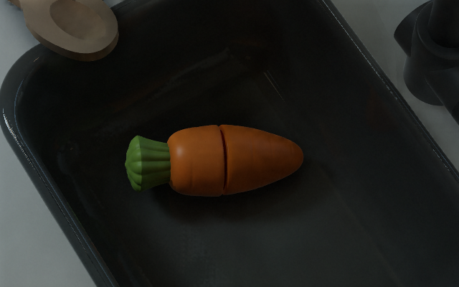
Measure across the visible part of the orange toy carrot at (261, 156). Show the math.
Physical size ≈ 2.9 cm
Edges: (260, 129), (263, 186)
Apparent size = √((263 − 260)² + (186 − 129)²) = 57 px
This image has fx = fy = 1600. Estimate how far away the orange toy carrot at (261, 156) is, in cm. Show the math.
Depth = focal length × physical size ÷ apparent size = 1600 × 2.9 ÷ 57 = 81.4 cm
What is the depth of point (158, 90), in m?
0.865
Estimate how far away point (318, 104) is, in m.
0.854
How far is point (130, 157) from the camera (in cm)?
81.6
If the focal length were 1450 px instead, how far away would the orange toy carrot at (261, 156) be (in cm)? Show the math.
Depth = focal length × physical size ÷ apparent size = 1450 × 2.9 ÷ 57 = 73.8 cm
